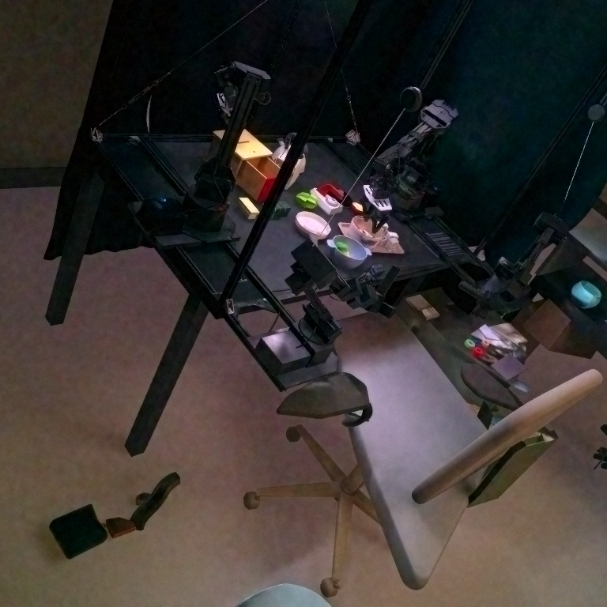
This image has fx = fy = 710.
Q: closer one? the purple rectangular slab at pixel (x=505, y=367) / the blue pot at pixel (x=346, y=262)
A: the blue pot
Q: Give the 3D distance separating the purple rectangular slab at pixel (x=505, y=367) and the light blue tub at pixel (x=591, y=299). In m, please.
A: 0.43 metres
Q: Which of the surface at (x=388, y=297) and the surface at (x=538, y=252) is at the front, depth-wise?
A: the surface at (x=538, y=252)
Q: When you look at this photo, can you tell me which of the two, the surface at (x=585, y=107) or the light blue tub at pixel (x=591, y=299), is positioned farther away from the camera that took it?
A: the light blue tub at pixel (x=591, y=299)
